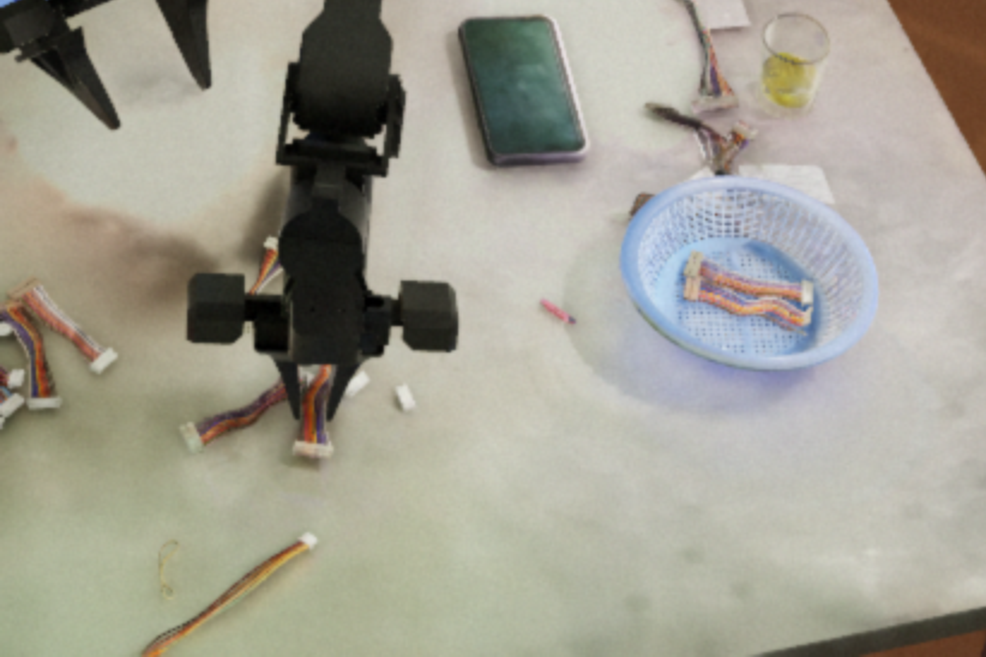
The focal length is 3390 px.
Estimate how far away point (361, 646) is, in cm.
227.2
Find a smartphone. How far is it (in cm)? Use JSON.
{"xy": [521, 128], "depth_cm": 262.3}
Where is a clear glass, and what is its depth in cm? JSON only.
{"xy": [795, 70], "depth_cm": 264.1}
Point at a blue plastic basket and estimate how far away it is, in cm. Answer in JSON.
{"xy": [814, 344], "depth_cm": 251.1}
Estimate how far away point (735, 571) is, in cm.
235.7
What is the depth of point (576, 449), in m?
2.42
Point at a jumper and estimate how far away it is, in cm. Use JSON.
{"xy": [25, 329], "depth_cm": 242.3}
